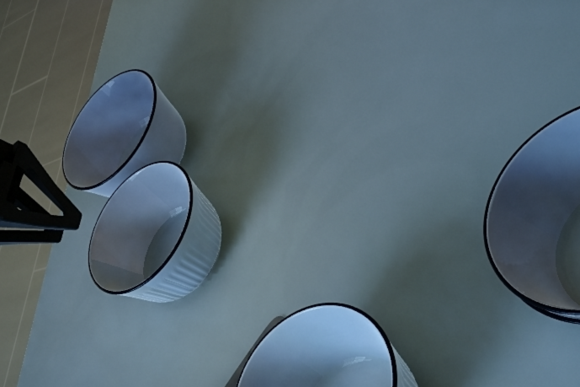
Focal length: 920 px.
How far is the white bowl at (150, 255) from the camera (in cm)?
71.1
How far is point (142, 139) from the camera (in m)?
0.74
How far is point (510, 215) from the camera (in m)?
0.47
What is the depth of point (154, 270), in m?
0.76
